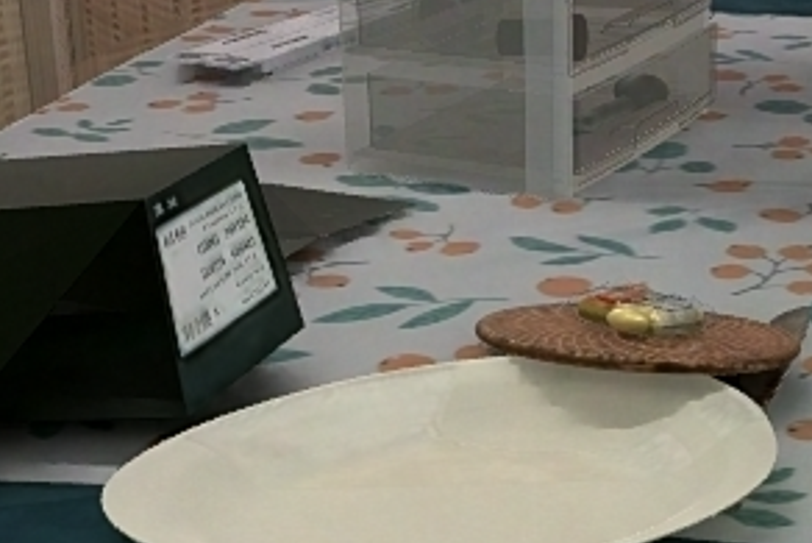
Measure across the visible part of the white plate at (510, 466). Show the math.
Physical size ≈ 25.6 cm
Edges: (106, 515), (772, 431)
Apparent size = √((772 − 106)² + (515 − 431)²) = 671 px
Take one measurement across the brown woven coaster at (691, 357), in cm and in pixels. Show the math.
Physical size ≈ 14.1 cm
Edges: (475, 330), (800, 351)
Apparent size = √((800 − 475)² + (351 − 330)²) = 326 px
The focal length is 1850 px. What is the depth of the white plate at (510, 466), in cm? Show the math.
Distance = focal length × physical size / apparent size = 1850 × 25.6 / 671 = 70.6 cm
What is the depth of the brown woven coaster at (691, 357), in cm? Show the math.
Distance = focal length × physical size / apparent size = 1850 × 14.1 / 326 = 80.0 cm
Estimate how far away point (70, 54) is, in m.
1.891
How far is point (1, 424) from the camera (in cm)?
79.2
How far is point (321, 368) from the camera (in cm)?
84.0
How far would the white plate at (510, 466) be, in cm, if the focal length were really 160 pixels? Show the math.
Distance = focal length × physical size / apparent size = 160 × 25.6 / 671 = 6.1 cm
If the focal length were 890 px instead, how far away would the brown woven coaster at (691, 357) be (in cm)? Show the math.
Distance = focal length × physical size / apparent size = 890 × 14.1 / 326 = 38.5 cm
